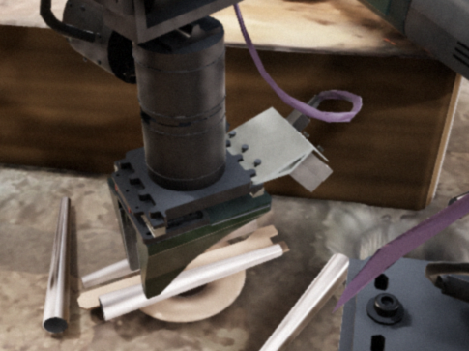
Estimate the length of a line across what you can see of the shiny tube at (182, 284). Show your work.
Actual size ≈ 15.9 cm
Endpoints: (100, 308), (282, 255)
Size in pixels = sqrt((282 - 100)^2 + (308 - 255)^2) = 190 px
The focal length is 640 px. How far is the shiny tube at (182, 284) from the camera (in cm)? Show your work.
Depth = focal length * actual size / size in pixels = 640 * 15.9 / 190 = 53.6 cm
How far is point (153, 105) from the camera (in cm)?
40.0
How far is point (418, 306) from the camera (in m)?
0.274
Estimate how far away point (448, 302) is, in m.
0.275
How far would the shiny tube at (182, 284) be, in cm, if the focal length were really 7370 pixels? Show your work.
Depth = focal length * actual size / size in pixels = 7370 * 15.9 / 190 = 616.8 cm
